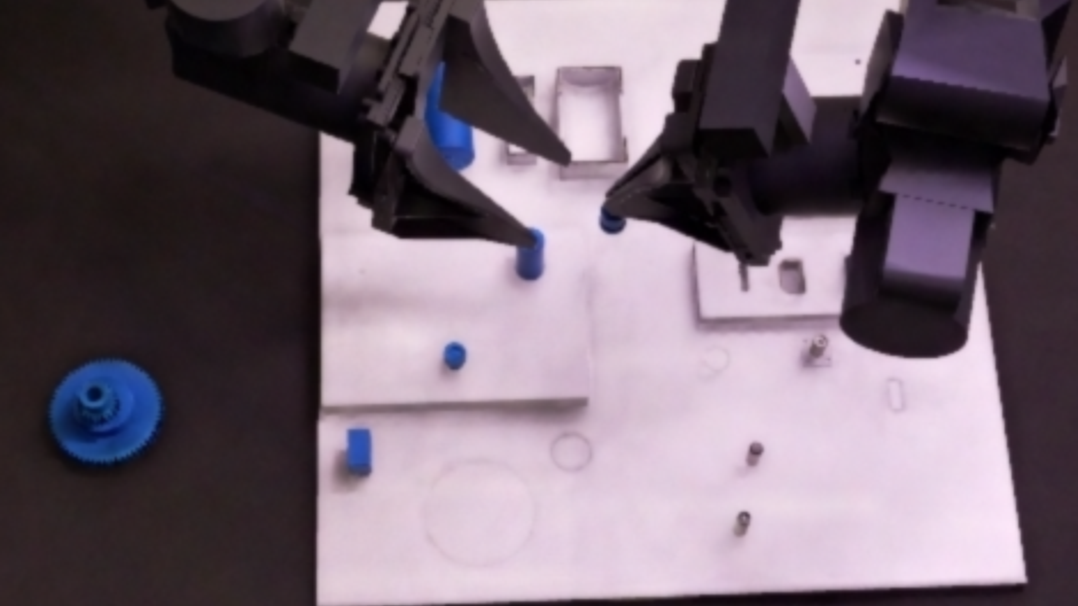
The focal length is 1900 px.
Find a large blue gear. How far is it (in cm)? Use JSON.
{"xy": [134, 416], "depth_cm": 106.6}
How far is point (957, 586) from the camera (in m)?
1.034
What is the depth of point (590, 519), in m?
1.046
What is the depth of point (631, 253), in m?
1.111
